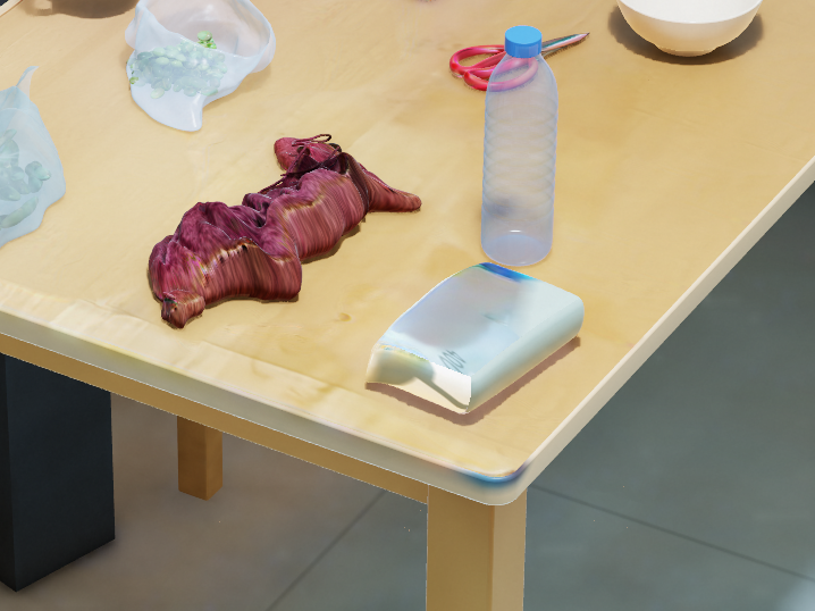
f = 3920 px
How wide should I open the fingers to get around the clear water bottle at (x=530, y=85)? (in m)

0.06m.

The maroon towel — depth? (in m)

3.34m.

